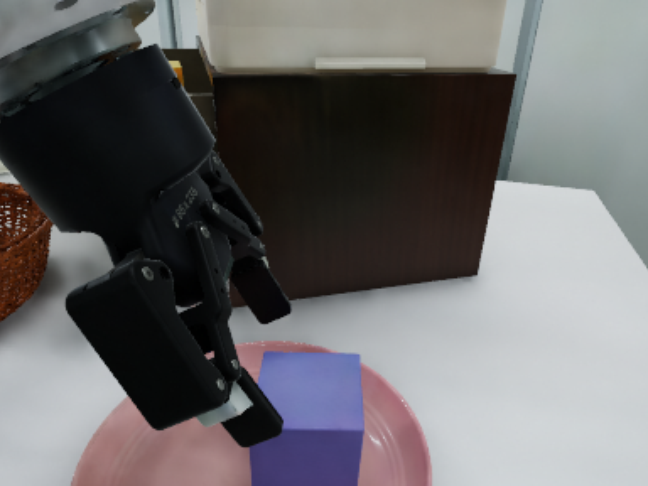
[request] The surface at column 409, row 421 vs the surface at column 361, row 201, which is nearer the lens?
[reply] surface at column 409, row 421
[request] How far back from the lens is the surface at column 510, row 412, in cm?
[reply] 34.7
[request] How much more remote from the camera is the surface at column 513, row 105 than the surface at column 429, row 216, in cm?
[reply] 87.4
[request] Roughly how far is the surface at column 513, row 105 from the surface at column 361, row 201 in the actual scene, in cm?
[reply] 108.5
[request] What's the difference between how far the surface at column 525, row 36 is and how far the surface at column 363, row 233 is from the camera, in cm?
[reply] 80.4
[request] Please give distance of the surface at column 409, row 421 from the surface at column 525, row 36. Answer in cm.
[reply] 125.2
